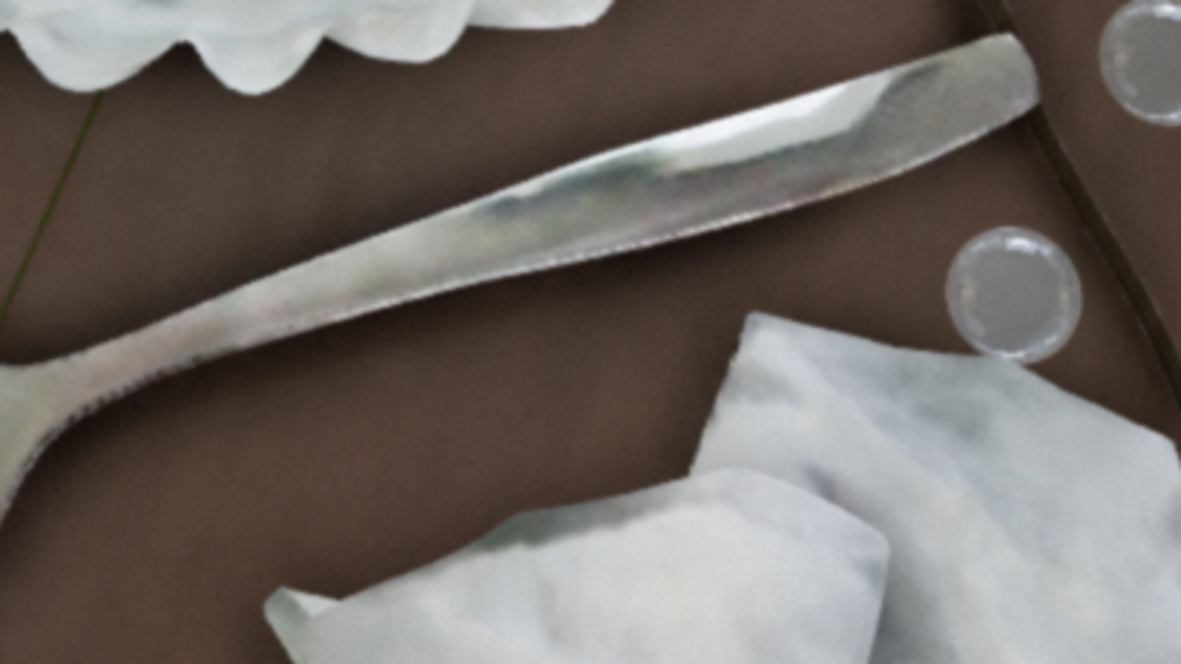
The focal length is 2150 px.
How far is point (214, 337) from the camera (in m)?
0.260
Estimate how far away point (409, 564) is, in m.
0.272
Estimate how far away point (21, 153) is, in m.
0.271
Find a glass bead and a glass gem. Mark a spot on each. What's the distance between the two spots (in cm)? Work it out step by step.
Glass bead: pixel (1145, 47), depth ~ 30.0 cm
Glass gem: pixel (1001, 268), depth ~ 28.8 cm
Offset in the image plane ~ 4.0 cm
Depth offset = 30.0 - 28.8 = 1.2 cm
Distance = sqrt(offset in the image plane**2 + depth offset**2) = sqrt(4.0**2 + 1.2**2) = 4.2 cm
